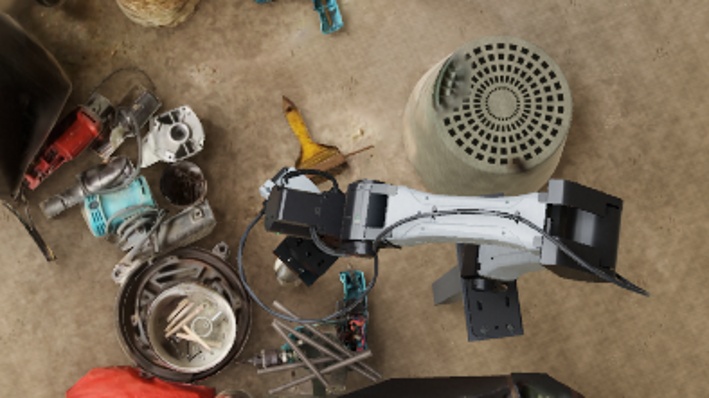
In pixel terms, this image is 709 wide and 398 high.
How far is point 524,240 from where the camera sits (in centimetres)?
111.3

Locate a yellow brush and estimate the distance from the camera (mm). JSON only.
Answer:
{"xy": [319, 155], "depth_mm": 2048}

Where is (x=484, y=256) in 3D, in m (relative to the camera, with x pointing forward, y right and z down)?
(1.360, 0.168, 0.074)

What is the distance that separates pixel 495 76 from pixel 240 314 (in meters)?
0.639

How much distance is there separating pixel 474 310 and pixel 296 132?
677 mm

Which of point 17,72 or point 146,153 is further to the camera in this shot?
point 146,153

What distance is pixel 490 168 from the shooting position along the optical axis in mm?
1868

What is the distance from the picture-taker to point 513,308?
151.5 centimetres

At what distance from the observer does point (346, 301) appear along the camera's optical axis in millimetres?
1980

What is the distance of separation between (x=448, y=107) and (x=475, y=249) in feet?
1.807

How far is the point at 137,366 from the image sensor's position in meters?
1.954

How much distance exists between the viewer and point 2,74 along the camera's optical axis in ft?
5.854

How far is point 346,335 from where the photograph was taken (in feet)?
6.452

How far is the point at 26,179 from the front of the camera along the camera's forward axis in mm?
1978

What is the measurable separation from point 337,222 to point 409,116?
82.2cm

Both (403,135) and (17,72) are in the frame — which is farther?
(403,135)

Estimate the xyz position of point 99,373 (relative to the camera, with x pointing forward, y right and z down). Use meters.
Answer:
(1.933, -0.470, 0.322)

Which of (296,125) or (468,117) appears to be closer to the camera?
(468,117)
